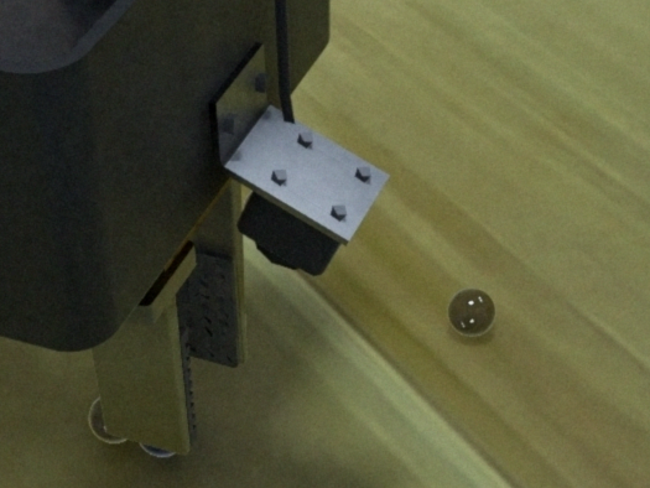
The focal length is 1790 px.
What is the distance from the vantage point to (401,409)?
1.706ft

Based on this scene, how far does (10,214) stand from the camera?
361 millimetres

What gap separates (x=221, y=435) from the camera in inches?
20.19

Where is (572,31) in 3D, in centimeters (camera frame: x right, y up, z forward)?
(9.2, 7.9, 67.5)

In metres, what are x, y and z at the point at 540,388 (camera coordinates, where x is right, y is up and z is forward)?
(0.062, -0.042, 0.526)

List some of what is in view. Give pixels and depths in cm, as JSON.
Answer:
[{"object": "glass bead", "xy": [476, 320], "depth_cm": 53.5}]

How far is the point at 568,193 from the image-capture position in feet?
1.961

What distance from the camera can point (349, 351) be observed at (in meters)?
0.540

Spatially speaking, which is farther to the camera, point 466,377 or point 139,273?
point 466,377

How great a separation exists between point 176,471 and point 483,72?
222mm

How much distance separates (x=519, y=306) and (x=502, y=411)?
0.047 metres

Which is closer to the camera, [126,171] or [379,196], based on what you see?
[126,171]

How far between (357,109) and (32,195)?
0.966ft

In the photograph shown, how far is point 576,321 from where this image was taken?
0.548m

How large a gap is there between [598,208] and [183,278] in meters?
0.209

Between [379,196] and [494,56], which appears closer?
[379,196]

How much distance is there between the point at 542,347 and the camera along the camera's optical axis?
0.539 metres

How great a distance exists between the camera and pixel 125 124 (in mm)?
366
